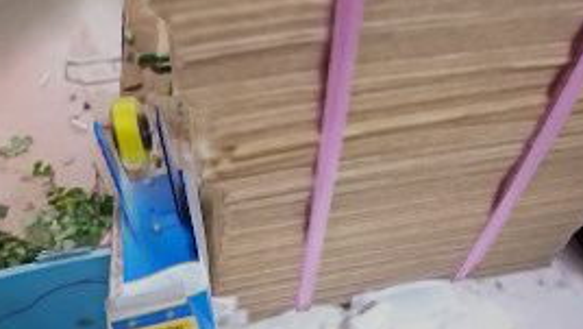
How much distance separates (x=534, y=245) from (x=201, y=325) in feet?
0.854

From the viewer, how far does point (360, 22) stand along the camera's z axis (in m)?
0.175

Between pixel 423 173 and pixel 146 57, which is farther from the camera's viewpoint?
pixel 146 57

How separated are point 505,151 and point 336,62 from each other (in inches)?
5.17

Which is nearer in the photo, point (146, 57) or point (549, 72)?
point (549, 72)

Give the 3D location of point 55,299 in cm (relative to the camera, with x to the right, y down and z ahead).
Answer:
(-52.5, 29.9, 87.3)

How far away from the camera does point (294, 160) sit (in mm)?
213

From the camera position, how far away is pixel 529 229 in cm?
31.8

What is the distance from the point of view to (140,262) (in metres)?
0.307

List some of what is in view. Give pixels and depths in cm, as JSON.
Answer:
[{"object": "blue tape dispenser", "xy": [168, 293], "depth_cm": 19.8}]

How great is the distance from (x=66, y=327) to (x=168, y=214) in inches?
31.53

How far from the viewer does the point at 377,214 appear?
10.44 inches

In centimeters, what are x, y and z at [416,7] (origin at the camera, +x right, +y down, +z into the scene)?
(5.0, -6.4, 18.3)

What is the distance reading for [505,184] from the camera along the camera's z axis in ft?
0.920

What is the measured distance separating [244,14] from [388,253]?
194 mm

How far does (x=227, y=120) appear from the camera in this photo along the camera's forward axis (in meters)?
0.192

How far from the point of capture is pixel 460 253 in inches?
12.56

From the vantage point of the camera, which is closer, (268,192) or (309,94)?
(309,94)
